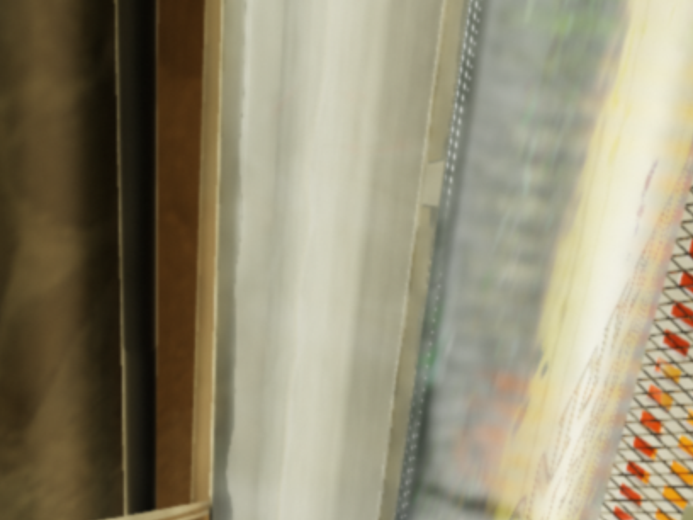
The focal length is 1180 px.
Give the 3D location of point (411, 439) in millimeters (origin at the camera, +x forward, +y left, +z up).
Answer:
(68, -4, -10)

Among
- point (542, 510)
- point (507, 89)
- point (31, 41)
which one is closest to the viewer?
point (507, 89)

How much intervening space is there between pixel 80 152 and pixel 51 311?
0.052ft

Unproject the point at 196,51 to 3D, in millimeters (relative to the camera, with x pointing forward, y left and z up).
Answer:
(117, 15, 21)

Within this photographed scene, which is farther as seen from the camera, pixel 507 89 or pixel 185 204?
pixel 185 204

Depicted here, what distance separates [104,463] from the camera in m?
0.131

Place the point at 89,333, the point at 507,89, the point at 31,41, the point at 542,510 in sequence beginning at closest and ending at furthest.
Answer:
the point at 507,89 < the point at 31,41 < the point at 89,333 < the point at 542,510

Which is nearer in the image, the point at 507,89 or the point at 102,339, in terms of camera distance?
the point at 507,89

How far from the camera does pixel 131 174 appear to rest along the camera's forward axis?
0.360ft

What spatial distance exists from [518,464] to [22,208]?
1.98 inches

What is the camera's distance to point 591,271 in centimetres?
11.5

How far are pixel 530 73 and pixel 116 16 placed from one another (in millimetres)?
49

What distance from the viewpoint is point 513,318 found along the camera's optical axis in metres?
0.084

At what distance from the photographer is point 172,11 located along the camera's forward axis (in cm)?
11.2

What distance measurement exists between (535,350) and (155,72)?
42 mm

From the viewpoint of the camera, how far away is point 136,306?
118mm

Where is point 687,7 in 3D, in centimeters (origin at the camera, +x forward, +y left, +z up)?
(12.3, -3.6, 2.7)

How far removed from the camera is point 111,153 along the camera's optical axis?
112 mm

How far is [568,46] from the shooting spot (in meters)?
0.073

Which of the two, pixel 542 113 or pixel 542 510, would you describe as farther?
pixel 542 510

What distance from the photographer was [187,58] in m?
0.117
